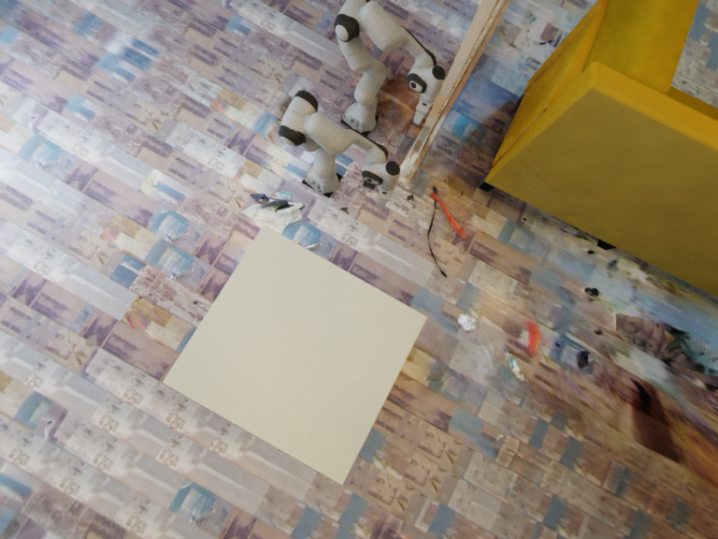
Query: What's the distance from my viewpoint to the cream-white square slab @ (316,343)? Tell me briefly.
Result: Depth: 0.90 m.
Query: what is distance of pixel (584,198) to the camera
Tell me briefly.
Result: Around 1.51 m.
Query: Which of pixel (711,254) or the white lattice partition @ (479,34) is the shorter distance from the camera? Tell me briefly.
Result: Closer: the white lattice partition @ (479,34)
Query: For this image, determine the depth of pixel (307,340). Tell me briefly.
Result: Close to 0.90 m.
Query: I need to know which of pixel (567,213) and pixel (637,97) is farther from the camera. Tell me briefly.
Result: The farther one is pixel (567,213).
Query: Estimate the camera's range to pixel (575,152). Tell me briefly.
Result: 1.28 m.
